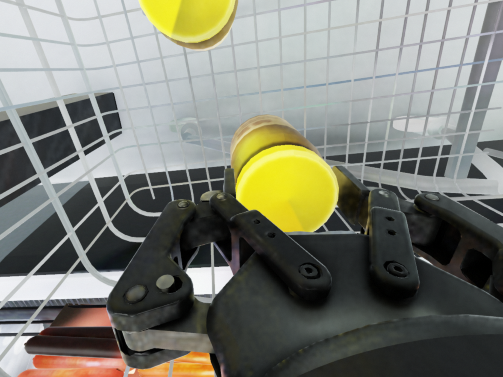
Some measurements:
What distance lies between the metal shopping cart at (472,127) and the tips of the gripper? Around 13.2 inches.
